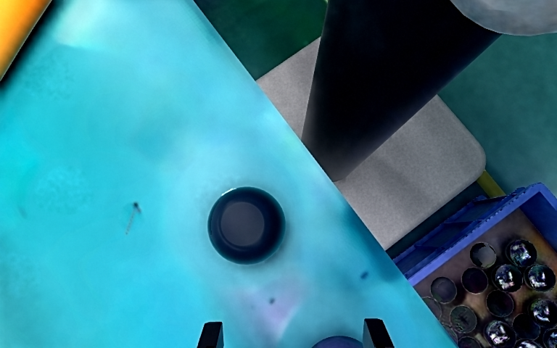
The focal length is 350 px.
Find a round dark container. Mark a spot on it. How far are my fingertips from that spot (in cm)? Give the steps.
Where the fingertips would meet: at (292, 331), depth ~ 17.0 cm
Round dark container: at (255, 215), depth ~ 24.6 cm
Ahead = object depth - fingertip depth = 24.6 - 17.0 = 7.6 cm
Right of the fingertips ~ -2.3 cm
Down from the fingertips ~ -4.8 cm
Distance = sqrt(ahead**2 + right**2 + down**2) = sqrt(7.6**2 + (-2.3)**2 + (-4.8)**2) = 9.3 cm
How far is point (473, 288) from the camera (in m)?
0.79
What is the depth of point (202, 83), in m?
0.30
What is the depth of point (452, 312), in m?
0.79
